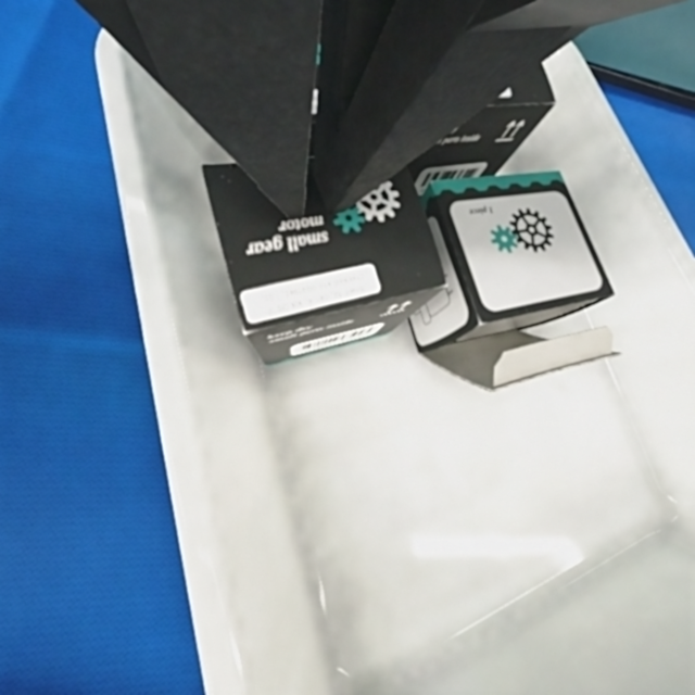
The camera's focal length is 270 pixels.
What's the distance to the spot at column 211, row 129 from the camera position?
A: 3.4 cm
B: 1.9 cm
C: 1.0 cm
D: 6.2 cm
A
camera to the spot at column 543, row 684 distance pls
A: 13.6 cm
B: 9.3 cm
B
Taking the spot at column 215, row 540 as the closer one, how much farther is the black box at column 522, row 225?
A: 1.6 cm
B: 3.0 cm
B
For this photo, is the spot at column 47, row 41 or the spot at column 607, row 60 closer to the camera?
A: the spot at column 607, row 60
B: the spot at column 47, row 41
B
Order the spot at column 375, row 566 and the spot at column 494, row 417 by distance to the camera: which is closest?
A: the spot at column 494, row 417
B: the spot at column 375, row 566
B
